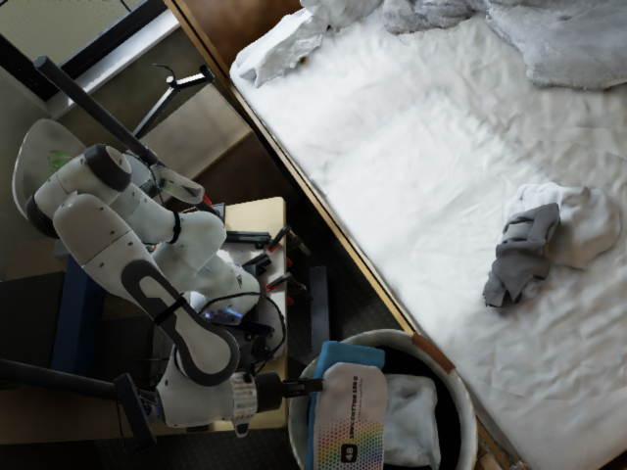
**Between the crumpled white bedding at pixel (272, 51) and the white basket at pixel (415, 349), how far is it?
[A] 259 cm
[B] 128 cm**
[B]

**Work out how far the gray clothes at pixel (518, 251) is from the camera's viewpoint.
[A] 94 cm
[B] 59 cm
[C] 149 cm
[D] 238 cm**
[C]

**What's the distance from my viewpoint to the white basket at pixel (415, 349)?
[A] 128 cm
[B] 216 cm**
[A]

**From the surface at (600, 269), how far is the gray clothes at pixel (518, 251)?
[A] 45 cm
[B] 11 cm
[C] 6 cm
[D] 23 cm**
[D]

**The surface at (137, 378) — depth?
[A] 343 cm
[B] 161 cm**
[B]

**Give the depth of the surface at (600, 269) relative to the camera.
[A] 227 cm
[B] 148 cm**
[B]

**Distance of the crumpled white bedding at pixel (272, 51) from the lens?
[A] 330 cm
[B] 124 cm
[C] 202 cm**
[C]

